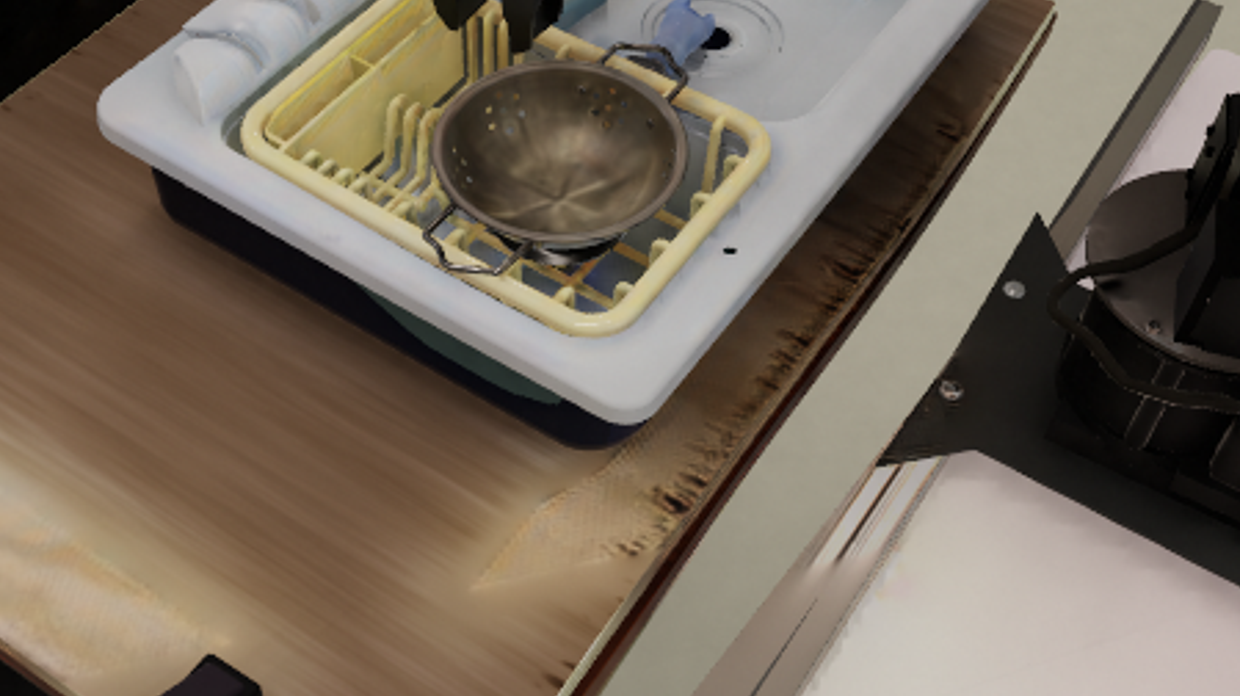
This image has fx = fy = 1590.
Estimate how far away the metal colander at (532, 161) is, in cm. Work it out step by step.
Actual size ≈ 10.0 cm
Endpoints: (436, 174), (687, 142)
Apparent size = √((687 - 436)² + (174 - 142)²) = 253 px
Depth = focal length · actual size / apparent size = 1590 · 10.0 / 253 = 62.8 cm
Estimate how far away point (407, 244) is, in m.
0.607
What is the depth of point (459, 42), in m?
0.702
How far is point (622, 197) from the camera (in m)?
0.646
